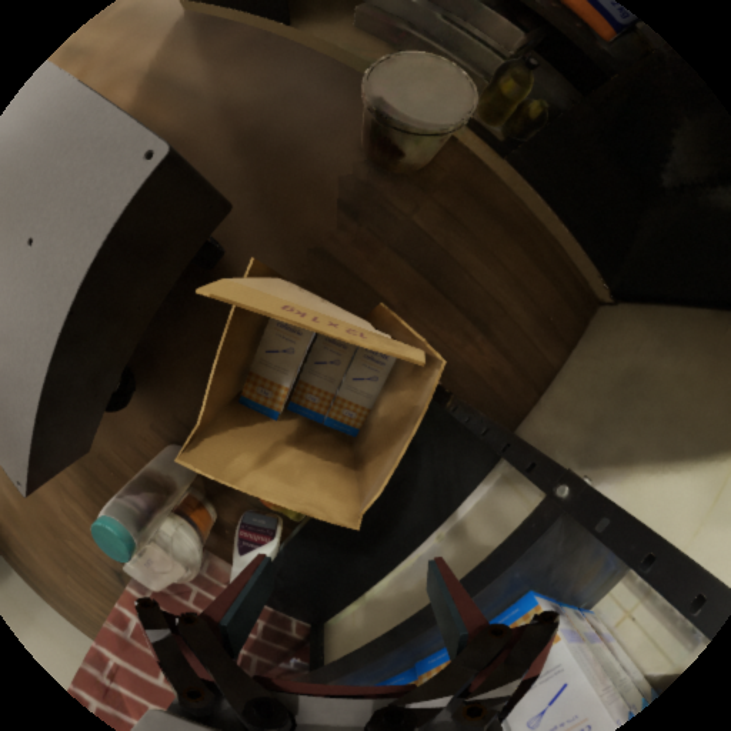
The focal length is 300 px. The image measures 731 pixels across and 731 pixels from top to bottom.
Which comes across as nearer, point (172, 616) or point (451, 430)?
point (172, 616)

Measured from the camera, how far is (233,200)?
1.805ft

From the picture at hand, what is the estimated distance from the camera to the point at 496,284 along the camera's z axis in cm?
63.7

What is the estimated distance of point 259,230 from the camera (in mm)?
570

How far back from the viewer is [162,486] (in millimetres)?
486

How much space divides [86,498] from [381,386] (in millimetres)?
1045

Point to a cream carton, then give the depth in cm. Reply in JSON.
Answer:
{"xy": [570, 613], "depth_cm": 20.3}

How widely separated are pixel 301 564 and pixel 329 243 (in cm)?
75.7

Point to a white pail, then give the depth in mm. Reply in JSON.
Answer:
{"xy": [403, 113], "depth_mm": 362}

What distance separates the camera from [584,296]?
0.66 meters

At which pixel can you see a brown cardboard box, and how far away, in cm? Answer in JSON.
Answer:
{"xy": [330, 480], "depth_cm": 38.2}

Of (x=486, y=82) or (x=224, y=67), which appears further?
(x=224, y=67)

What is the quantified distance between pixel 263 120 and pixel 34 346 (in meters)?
0.64

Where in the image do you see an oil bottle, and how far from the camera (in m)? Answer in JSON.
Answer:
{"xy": [501, 96], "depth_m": 0.395}

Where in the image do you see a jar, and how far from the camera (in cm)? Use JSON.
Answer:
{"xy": [146, 507], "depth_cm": 41.5}

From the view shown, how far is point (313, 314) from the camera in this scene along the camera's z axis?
24.7cm

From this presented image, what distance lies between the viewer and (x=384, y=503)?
2.062ft

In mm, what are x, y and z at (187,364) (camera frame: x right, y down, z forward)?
(-400, -2, 606)

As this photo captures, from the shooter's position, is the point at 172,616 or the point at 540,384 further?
the point at 540,384

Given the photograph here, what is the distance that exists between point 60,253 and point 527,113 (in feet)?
2.68

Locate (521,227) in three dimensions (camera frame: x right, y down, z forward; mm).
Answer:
(376, -332, 616)

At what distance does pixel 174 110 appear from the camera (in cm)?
47.5
